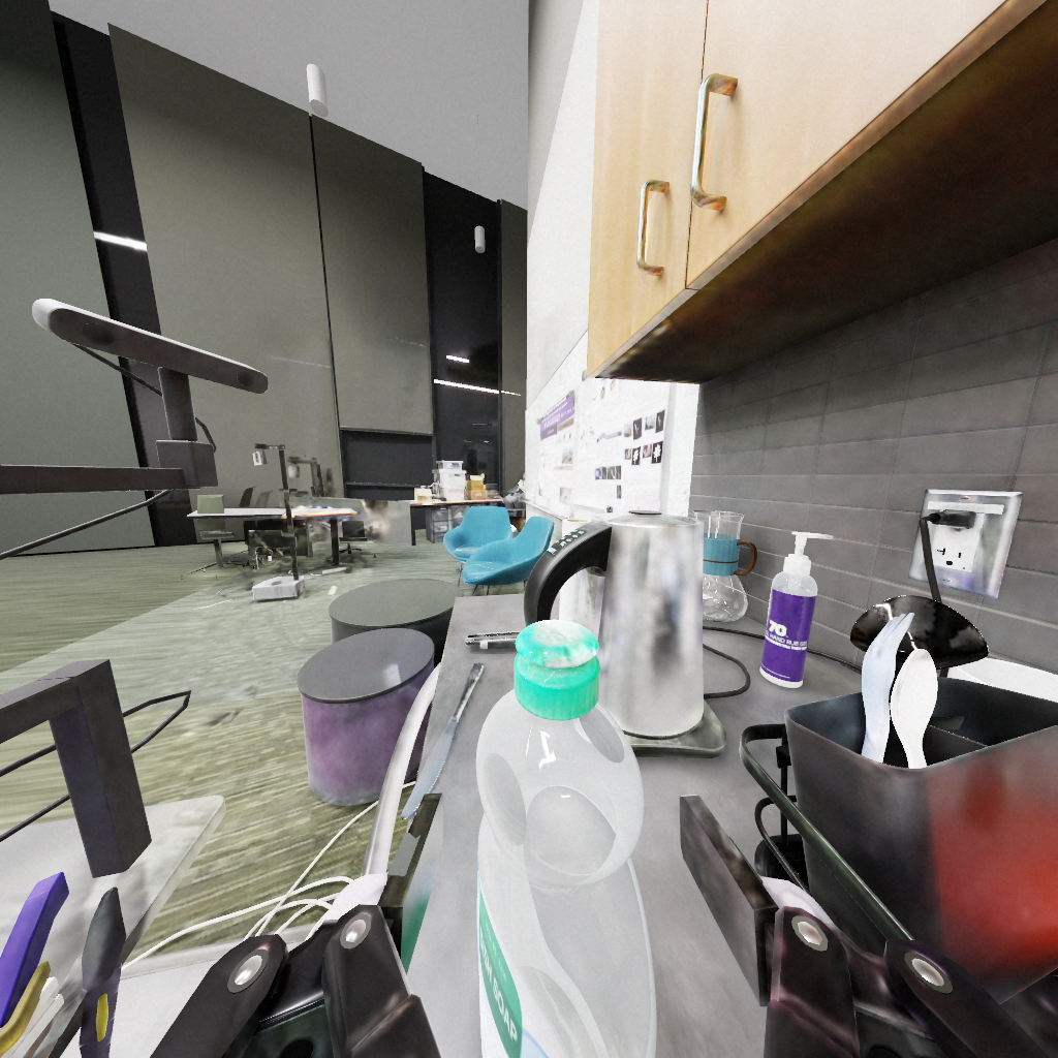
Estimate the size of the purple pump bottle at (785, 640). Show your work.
Real span ≈ 15.5 cm
Edges: (779, 685), (796, 575)
Span in pixels = √((796 - 779)² + (685 - 575)²) = 111 px
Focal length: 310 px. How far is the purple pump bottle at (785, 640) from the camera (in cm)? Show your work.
Depth = focal length × real span / span in pixels = 310 × 15.5 / 111 = 43.3 cm
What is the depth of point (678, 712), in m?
0.32
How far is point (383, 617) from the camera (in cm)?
162.7
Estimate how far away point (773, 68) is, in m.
0.26
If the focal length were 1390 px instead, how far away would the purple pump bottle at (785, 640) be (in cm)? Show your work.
Depth = focal length × real span / span in pixels = 1390 × 15.5 / 111 = 194.1 cm
